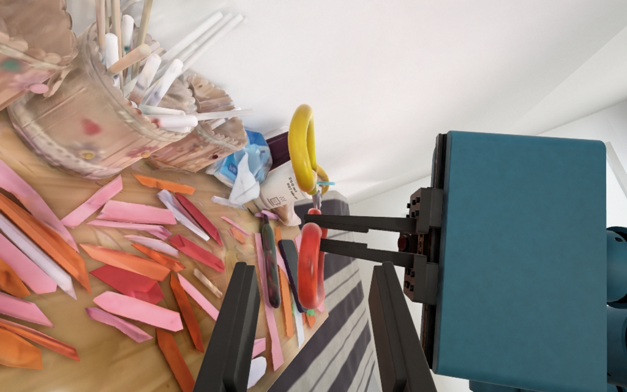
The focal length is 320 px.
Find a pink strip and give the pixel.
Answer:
(138,336)

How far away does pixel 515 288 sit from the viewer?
17.3cm

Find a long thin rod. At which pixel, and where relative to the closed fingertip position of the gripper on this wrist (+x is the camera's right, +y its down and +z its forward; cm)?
[188, 64], offset (-12.7, -16.9, 19.8)

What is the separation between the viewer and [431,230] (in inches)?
7.58

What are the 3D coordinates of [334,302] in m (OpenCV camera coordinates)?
(0.102, 0.515, 1.533)

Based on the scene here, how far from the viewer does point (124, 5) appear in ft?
0.80

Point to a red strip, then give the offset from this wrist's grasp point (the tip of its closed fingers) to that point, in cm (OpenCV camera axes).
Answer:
[206, 257], offset (-14.1, 4.7, 29.3)

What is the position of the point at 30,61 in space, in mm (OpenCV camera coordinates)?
(-178, -85, 200)

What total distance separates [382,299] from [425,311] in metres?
0.10

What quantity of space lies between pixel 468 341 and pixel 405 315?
0.321ft

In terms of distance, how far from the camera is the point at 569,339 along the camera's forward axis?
16.6 centimetres

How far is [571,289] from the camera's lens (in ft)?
0.56

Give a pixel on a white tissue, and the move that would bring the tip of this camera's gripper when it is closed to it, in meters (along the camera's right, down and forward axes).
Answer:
(244, 187), offset (-0.119, -0.049, 0.417)

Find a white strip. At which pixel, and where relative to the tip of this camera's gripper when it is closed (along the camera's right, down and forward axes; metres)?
(44, 259), offset (-0.206, 0.014, 0.117)

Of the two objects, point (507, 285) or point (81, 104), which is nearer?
point (507, 285)

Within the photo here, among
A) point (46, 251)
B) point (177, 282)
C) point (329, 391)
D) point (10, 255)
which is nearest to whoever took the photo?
point (10, 255)

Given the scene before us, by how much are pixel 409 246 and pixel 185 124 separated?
0.678 feet

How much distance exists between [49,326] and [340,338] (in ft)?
4.71

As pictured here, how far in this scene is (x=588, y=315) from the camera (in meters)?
0.17

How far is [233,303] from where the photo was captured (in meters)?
0.10

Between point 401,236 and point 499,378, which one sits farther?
point 401,236

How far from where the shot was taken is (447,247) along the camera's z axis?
0.591 feet
